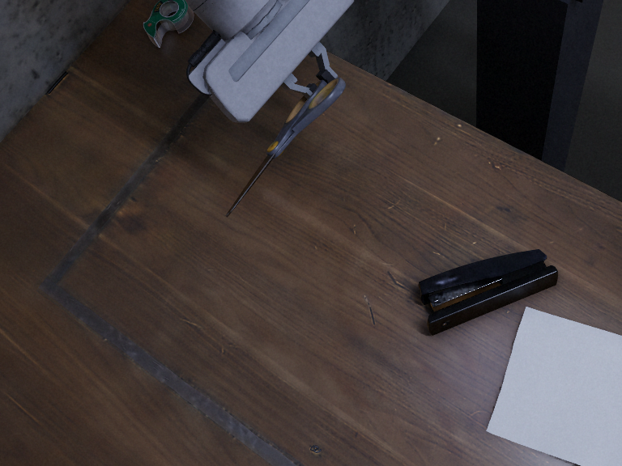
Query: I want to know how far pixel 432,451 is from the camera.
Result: The depth is 32.4 inches.
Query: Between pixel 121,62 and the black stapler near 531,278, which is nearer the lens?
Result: The closer one is the black stapler near 531,278.
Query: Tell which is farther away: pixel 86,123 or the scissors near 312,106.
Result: I'd go with pixel 86,123.
